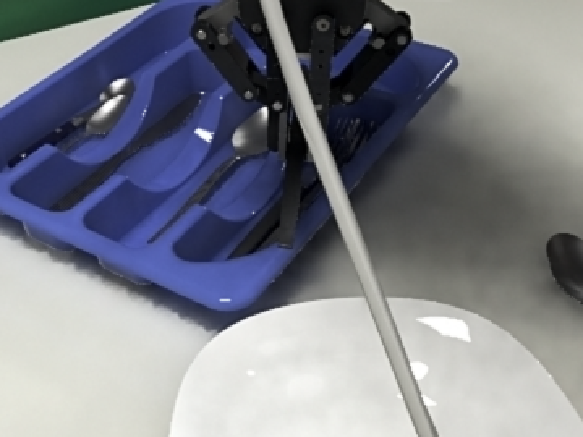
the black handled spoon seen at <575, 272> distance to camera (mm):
584
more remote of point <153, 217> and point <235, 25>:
point <235, 25>
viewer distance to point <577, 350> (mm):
538
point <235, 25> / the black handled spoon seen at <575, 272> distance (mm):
373
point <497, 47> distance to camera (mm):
819
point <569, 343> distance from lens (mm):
542
